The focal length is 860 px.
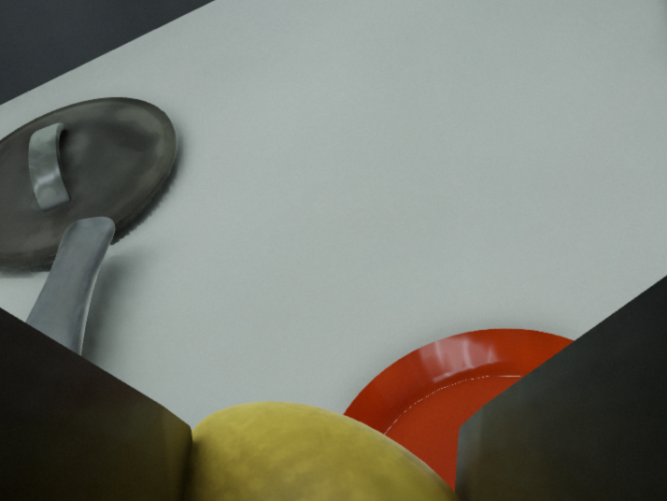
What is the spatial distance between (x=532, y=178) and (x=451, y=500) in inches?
9.32

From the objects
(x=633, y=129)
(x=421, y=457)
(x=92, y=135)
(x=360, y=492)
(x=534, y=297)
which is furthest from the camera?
(x=92, y=135)

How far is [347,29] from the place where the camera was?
430mm

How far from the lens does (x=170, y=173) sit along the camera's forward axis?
383 mm

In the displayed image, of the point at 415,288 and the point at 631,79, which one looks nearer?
the point at 415,288

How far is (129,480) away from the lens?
0.078 meters

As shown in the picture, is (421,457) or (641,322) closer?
(641,322)

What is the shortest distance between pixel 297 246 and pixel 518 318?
0.304 feet

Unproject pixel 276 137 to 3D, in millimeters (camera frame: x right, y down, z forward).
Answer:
(-25, -50, 382)

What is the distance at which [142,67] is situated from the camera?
0.456 m

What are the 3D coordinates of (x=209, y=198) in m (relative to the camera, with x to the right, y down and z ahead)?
(-0.052, -0.022, 0.364)

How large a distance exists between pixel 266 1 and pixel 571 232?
0.248 m

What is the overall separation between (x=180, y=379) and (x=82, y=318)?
4.2 centimetres

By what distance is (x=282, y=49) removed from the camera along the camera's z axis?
433 mm

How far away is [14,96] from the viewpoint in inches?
30.12

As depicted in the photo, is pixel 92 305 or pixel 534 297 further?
pixel 92 305

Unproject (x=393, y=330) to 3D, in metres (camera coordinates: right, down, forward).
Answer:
(0.020, 0.027, 0.289)

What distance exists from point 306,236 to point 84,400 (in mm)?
266

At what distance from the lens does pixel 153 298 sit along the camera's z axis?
0.330 meters

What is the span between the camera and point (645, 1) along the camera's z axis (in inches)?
15.06

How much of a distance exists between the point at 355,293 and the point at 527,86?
0.414 ft

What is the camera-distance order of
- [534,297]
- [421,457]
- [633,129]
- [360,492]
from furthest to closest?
1. [633,129]
2. [534,297]
3. [421,457]
4. [360,492]

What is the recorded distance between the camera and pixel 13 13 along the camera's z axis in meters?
0.726
